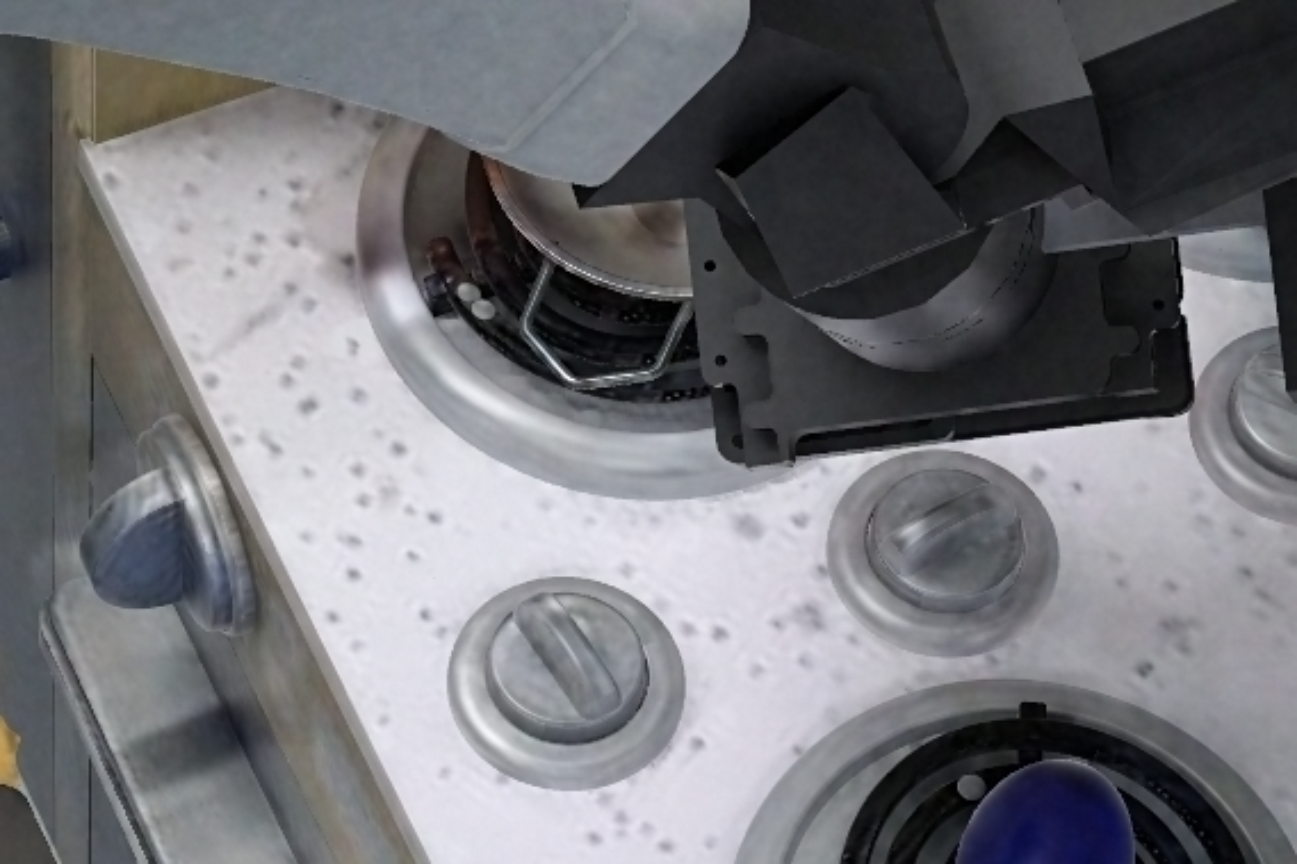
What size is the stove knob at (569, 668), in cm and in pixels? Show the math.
Real span ≈ 3.6 cm
Opposite edges: (485, 663), (644, 673)
Span in pixels = √((644 − 485)² + (673 − 663)²) = 159 px
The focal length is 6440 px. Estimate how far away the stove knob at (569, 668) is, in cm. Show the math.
Depth = focal length × real span / span in pixels = 6440 × 3.6 / 159 = 145.8 cm
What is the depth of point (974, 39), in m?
1.214
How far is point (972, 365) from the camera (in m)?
1.333
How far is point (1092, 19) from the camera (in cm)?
121.0
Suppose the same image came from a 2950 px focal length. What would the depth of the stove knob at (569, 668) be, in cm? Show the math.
Depth = focal length × real span / span in pixels = 2950 × 3.6 / 159 = 66.8 cm
